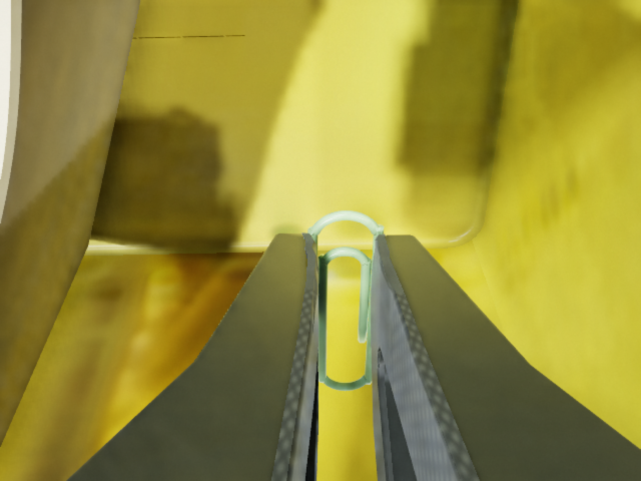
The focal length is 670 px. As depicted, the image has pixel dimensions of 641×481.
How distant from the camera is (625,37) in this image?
93 mm

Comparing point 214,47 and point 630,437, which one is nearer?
point 630,437

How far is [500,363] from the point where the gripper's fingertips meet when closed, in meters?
0.039

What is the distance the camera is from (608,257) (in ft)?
0.334

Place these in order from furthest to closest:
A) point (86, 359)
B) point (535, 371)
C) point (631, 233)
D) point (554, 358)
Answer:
point (86, 359) → point (554, 358) → point (631, 233) → point (535, 371)

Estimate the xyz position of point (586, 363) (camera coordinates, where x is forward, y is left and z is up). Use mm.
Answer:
(112, -44, -20)

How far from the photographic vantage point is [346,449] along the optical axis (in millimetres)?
128

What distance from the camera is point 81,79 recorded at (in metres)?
0.097

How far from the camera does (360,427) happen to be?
13.2cm

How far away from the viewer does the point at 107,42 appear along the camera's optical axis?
11.0cm

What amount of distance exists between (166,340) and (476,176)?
0.270 feet

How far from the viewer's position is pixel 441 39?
14.2 cm

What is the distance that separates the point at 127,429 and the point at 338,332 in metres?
0.109

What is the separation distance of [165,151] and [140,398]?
0.186ft

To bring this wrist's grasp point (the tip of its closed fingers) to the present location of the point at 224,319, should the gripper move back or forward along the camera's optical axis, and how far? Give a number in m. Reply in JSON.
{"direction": "back", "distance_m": 0.029}

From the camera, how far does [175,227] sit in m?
0.171

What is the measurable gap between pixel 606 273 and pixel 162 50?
0.322 ft

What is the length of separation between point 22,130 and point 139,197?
0.094 m

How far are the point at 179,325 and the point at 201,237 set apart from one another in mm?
28

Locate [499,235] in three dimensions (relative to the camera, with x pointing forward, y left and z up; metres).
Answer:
(0.157, -0.042, 0.001)

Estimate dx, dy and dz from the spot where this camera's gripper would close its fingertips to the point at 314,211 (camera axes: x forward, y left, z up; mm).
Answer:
(79, 4, 11)

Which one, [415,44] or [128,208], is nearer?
[415,44]

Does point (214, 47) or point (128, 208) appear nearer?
point (214, 47)

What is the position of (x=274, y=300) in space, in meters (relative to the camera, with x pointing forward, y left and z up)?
(0.064, 0.004, -0.006)

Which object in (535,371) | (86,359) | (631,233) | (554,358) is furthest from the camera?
(86,359)

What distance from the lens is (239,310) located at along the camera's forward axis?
62 millimetres

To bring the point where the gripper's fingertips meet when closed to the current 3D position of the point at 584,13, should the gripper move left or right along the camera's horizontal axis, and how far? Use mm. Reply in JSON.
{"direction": "right", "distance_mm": 38}
